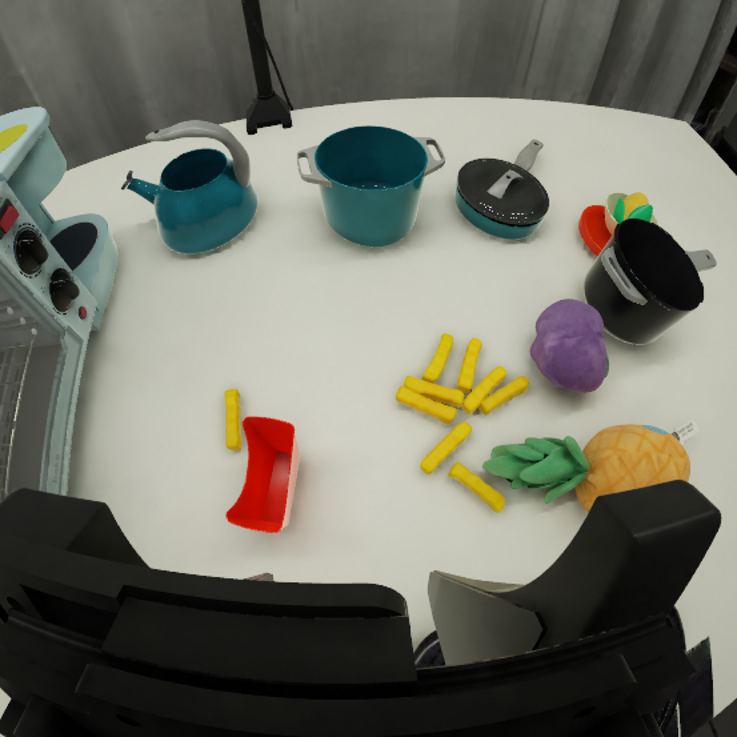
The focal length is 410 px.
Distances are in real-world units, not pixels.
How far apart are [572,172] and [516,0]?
0.449m

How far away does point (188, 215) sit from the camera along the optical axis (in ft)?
1.217

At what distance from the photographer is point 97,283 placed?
0.354 metres

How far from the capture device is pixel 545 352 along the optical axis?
0.323m

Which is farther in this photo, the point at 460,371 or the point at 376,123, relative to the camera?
the point at 376,123

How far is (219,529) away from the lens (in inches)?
11.73

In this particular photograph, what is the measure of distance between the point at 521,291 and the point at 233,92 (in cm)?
66.9

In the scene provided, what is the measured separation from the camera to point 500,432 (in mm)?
338

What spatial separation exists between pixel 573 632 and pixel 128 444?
14.55 inches

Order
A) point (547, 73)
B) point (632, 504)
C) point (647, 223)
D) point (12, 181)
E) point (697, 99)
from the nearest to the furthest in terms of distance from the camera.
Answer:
point (632, 504)
point (12, 181)
point (647, 223)
point (547, 73)
point (697, 99)

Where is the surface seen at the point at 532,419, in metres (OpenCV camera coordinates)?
(0.145, 0.045, 0.343)

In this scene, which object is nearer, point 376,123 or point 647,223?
point 647,223

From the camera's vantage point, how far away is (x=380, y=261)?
41.3 cm

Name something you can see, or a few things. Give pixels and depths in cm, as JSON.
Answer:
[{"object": "black saucepan", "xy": [643, 303], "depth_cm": 31.0}, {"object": "purple plush vegetable", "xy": [568, 360], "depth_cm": 31.0}, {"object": "teal pot", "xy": [364, 163], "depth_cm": 43.4}, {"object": "yellow fry", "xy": [429, 463], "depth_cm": 31.5}]

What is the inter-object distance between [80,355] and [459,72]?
0.852m

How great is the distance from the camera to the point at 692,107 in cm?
98.9

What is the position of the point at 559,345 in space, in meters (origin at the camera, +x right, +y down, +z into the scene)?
(0.158, -0.017, 0.316)

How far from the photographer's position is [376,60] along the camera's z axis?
2.059 feet
